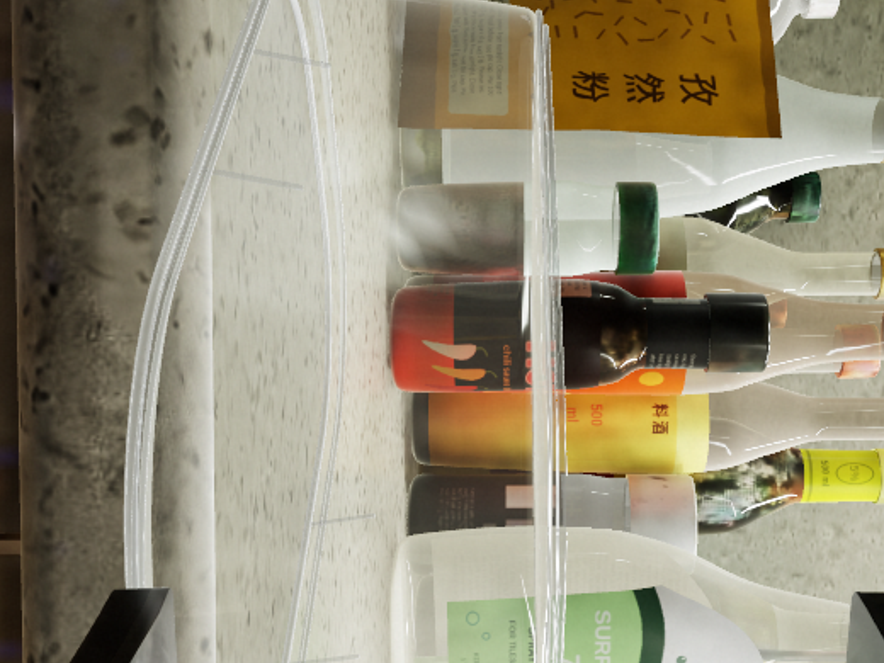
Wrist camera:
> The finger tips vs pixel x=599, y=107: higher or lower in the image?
In the image, the finger tips appear lower than pixel x=599, y=107.
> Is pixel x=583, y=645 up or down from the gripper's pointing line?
In the gripper's frame, pointing straight at pixel x=583, y=645 requires the gripper to move down.
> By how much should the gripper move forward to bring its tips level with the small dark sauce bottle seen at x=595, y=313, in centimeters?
Moving straight along its axis, the tool tip reaches the level of the small dark sauce bottle seen at x=595, y=313 after 35.3 cm.
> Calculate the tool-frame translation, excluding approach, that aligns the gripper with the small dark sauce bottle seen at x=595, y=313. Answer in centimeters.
To line the gripper up with the small dark sauce bottle seen at x=595, y=313 in its own frame, it should move 4.0 cm to the right and 4.1 cm down.
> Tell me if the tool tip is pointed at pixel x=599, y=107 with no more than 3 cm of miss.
no
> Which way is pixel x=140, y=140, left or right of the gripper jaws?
Relative to my fingers, pixel x=140, y=140 is on my left.
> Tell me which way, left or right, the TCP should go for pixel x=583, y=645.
To grasp pixel x=583, y=645, the jaws have to slide right.
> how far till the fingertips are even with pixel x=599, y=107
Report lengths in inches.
In the pointing direction, the distance still to close between the jaws and pixel x=599, y=107 is 16.0 in.
